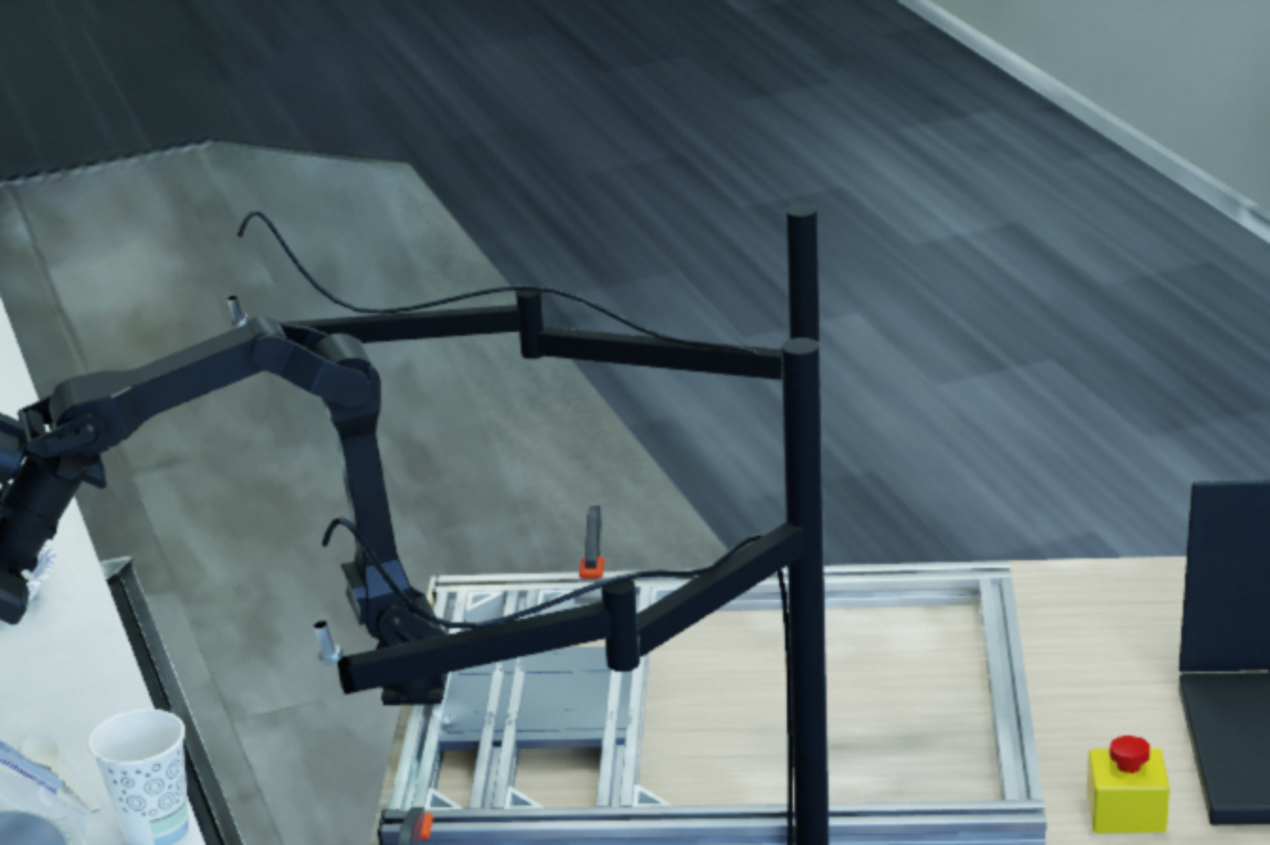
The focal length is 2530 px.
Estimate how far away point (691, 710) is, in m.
2.647
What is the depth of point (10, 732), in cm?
253.3
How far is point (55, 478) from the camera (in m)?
2.379
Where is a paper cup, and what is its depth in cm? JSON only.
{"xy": [140, 804], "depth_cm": 230.1}
